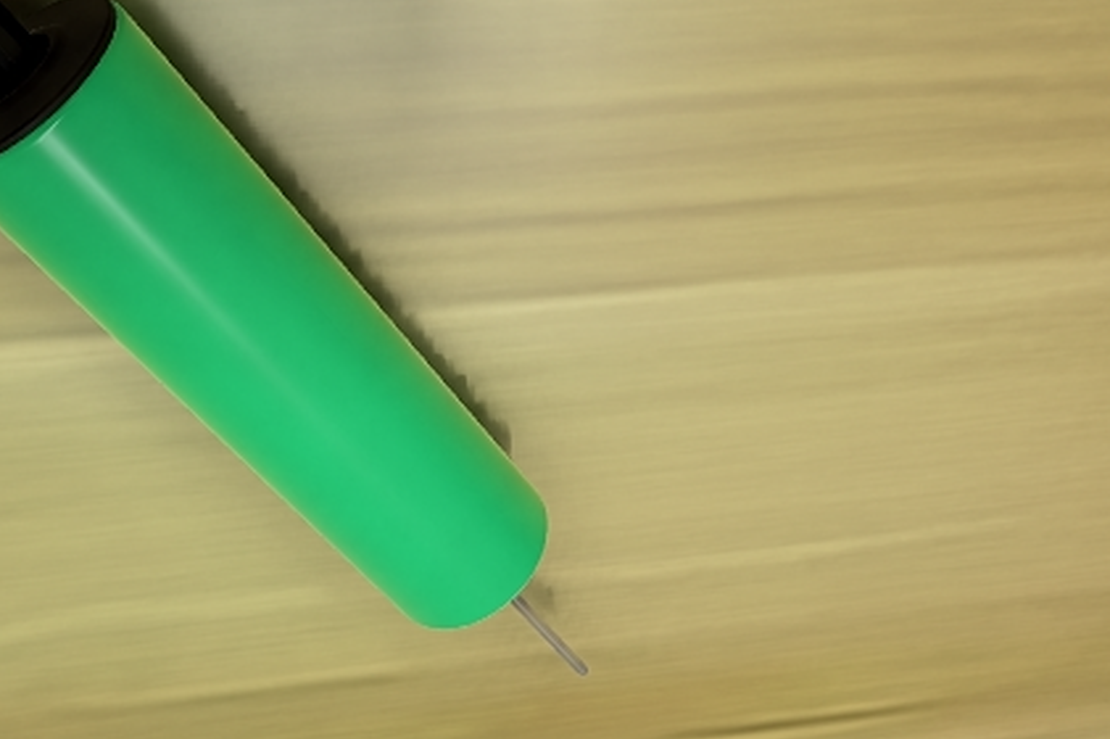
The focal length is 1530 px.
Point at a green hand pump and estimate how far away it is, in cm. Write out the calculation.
Location: (122, 157)
Edges: (63, 289), (234, 139)
Size in the image = sqrt((234 - 63)^2 + (289 - 139)^2) = 227 px
Real size ≈ 2.9 cm
Depth = focal length * real size / size in the image = 1530 * 2.9 / 227 = 19.5 cm
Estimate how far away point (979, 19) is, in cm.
22.6
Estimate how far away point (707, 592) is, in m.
0.287
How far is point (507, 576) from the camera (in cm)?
23.4
